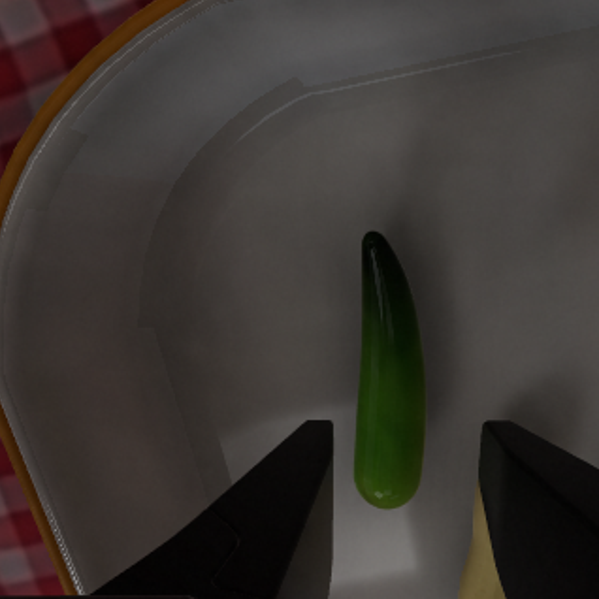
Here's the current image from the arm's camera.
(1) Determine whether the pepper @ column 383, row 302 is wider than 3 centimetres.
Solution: no
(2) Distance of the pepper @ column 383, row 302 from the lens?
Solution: 12 centimetres
